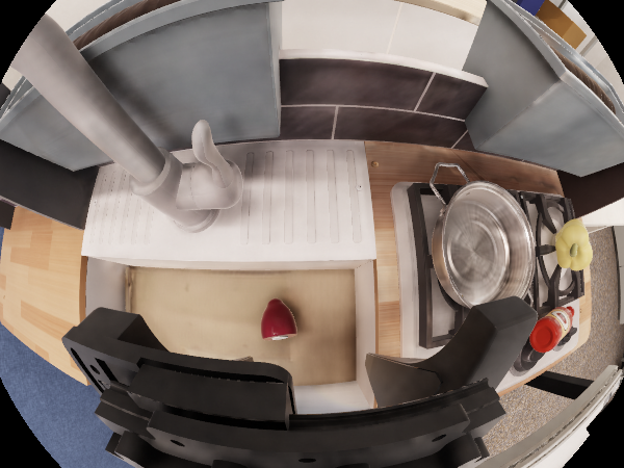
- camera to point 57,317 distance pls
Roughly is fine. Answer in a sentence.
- In camera coordinates, point 57,317 has a depth of 6 in.
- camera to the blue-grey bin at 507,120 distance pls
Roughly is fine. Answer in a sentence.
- In camera coordinates, the blue-grey bin at 507,120 has a depth of 4 in.
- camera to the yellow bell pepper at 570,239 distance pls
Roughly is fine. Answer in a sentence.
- In camera coordinates, the yellow bell pepper at 570,239 has a depth of 5 in.
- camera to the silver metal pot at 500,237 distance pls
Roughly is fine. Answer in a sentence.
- In camera coordinates, the silver metal pot at 500,237 has a depth of 6 in.
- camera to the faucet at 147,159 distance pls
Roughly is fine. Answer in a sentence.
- In camera coordinates, the faucet at 147,159 has a depth of 4 in.
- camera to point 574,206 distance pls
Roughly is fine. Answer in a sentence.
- In camera coordinates, point 574,206 has a depth of 7 in.
